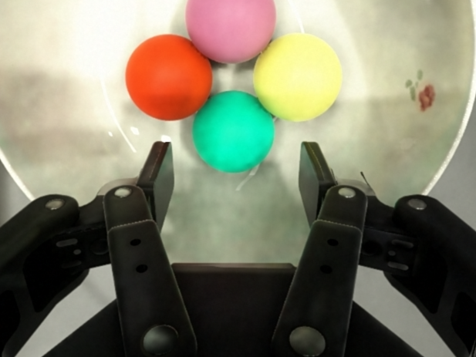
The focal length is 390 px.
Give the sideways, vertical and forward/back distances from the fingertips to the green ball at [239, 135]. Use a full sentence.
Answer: Your fingertips get to the green ball at [239, 135] if you move the hand 0.1 inches right, 0.3 inches up and 0.3 inches forward.
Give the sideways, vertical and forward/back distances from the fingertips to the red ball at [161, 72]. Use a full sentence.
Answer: Your fingertips get to the red ball at [161, 72] if you move the hand 1.2 inches left, 1.4 inches up and 0.4 inches forward.
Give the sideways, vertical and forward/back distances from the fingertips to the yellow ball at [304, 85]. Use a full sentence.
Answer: Your fingertips get to the yellow ball at [304, 85] if you move the hand 1.1 inches right, 1.2 inches up and 0.2 inches forward.
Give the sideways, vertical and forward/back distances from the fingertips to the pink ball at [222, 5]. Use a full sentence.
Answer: Your fingertips get to the pink ball at [222, 5] if you move the hand 0.2 inches left, 2.4 inches up and 0.4 inches forward.
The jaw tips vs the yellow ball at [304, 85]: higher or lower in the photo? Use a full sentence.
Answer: In the photo, the jaw tips appear lower than the yellow ball at [304, 85].
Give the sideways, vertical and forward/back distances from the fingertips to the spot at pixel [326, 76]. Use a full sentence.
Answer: Your fingertips get to the spot at pixel [326, 76] if you move the hand 1.5 inches right, 1.3 inches up and 0.3 inches forward.
